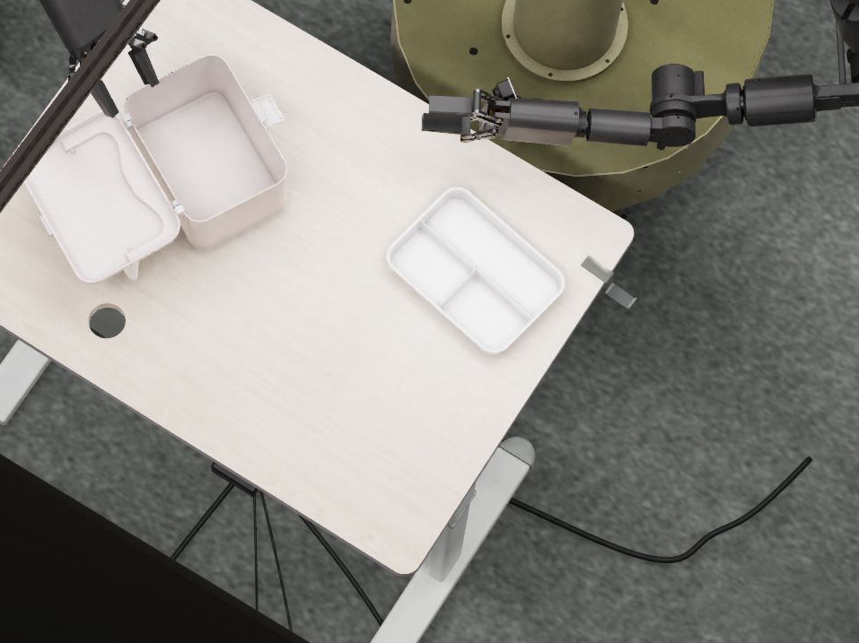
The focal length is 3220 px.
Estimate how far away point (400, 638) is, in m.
4.879
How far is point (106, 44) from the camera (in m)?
3.133
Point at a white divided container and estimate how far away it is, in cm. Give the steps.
Pixel: (500, 307)
Edges: (417, 218), (534, 322)
Size in pixels = √((534 − 417)² + (322 − 218)²) = 157 px
Physical size ≈ 21.8 cm
Depth = focal length × physical size ÷ size in pixels = 3220 × 21.8 ÷ 157 = 447.1 cm
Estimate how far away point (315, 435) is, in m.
4.371
